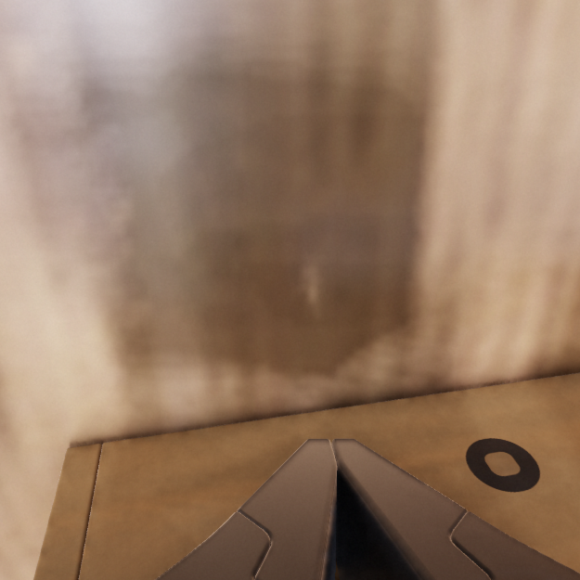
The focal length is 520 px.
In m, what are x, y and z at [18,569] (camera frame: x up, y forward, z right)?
(-0.069, 0.129, -0.067)

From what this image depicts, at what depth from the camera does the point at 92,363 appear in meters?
0.11

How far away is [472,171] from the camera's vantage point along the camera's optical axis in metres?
0.10

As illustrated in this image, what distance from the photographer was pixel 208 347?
109 millimetres

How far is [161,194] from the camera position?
0.09m

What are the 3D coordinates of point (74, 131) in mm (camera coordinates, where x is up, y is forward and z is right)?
(26, 85, -35)

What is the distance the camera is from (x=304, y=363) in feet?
0.38

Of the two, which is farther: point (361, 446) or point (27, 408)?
point (27, 408)

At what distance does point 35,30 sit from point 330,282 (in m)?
0.07

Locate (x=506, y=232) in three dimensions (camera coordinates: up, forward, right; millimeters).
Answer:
(12, 109, 45)

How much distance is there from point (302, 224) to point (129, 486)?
6.2 cm

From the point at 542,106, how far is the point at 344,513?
80 mm

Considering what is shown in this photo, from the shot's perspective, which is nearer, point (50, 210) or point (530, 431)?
point (50, 210)

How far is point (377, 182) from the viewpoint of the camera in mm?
98

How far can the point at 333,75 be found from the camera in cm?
8.8

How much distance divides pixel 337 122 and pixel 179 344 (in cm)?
5.3

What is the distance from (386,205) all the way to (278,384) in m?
0.05

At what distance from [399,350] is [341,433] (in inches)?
0.90

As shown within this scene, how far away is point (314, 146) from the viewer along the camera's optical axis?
0.09 metres

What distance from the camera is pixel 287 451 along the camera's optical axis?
0.361ft

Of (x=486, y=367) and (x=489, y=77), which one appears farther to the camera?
(x=486, y=367)
